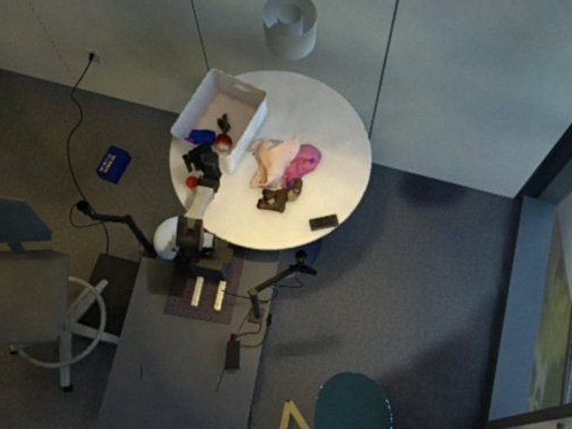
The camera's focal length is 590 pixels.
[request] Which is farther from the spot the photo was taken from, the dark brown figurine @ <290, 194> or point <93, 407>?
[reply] point <93, 407>
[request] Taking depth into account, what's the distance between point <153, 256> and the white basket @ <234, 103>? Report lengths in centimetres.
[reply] 81
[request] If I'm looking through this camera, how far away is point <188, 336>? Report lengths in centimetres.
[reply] 266
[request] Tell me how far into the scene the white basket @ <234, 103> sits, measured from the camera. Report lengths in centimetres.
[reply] 289
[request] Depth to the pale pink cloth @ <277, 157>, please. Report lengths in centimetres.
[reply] 265
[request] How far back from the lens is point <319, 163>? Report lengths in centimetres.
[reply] 276
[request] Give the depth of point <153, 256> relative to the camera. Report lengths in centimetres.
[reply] 280
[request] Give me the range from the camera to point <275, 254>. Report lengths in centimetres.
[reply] 281
